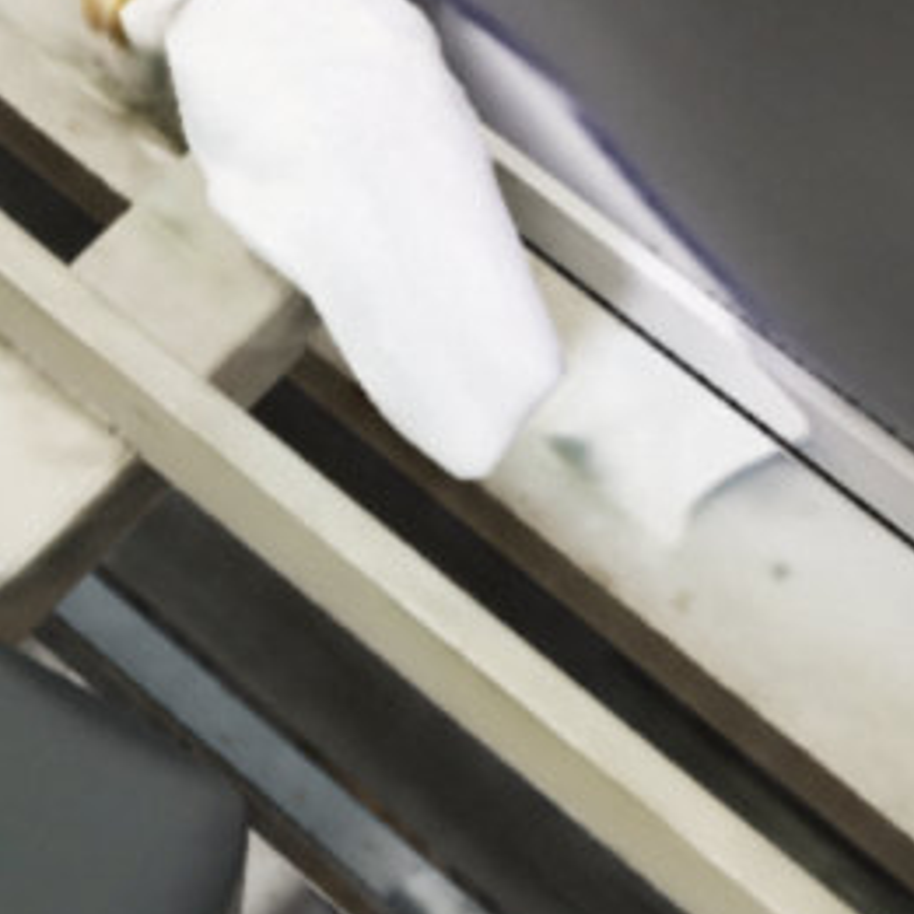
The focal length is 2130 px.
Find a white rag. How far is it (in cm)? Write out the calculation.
Position in the image: (313, 61)
Edges: (256, 251), (458, 84)
Span in pixels = sqrt((458 - 256)^2 + (251 - 84)^2) = 262 px
Actual span ≈ 5.2 cm
Distance = focal length * actual span / span in pixels = 2130 * 5.2 / 262 = 42.3 cm
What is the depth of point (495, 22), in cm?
43.3
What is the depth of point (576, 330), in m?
0.469
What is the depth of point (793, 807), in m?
0.678
